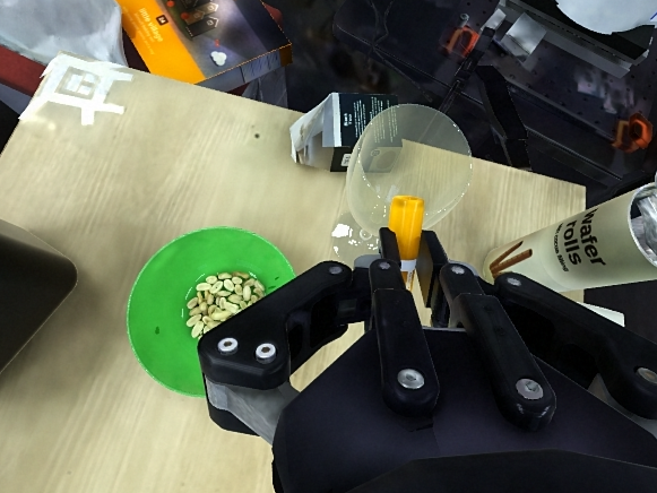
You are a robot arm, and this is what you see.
* **measured distance the point at (226, 371) to the cylindrical canister located at (656, 223):** 30 cm
* **measured distance the green bowl located at (163, 313) to the point at (266, 333):** 31 cm
* **measured distance the point at (247, 58) to the point at (564, 5):** 50 cm
* **measured distance the point at (441, 414) to the point at (398, 424):** 1 cm
* **farther object (the green bowl located at (163, 313) | the cylindrical canister located at (656, 223)):** The green bowl
* **the point at (564, 5) distance from lens:** 40 cm
